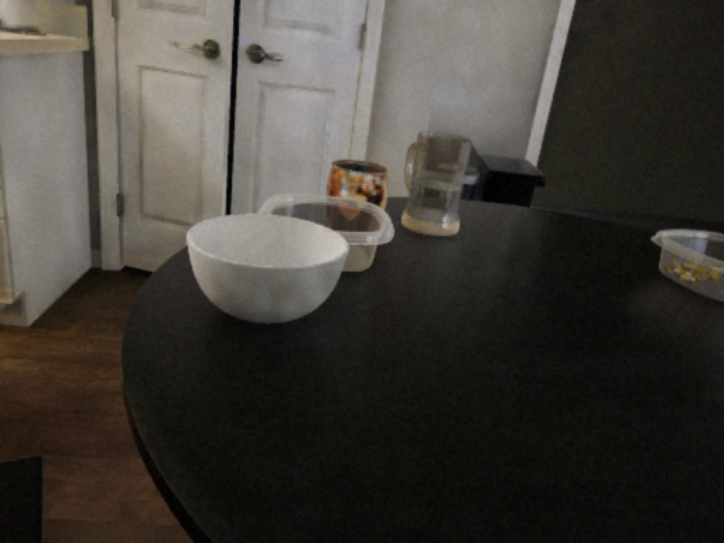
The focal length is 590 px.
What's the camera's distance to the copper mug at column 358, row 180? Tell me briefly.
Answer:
Somewhere near 85.9 cm.
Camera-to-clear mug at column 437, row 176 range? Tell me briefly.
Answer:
91.6 cm or so.
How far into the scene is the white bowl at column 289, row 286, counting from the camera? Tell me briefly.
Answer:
Maybe 54.5 cm.
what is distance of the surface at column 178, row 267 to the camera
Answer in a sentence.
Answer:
It's about 70.6 cm away.
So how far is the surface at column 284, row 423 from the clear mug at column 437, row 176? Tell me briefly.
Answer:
Best guess: 56.0 cm.
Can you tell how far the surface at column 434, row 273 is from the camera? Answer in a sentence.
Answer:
The depth is 79.4 cm.
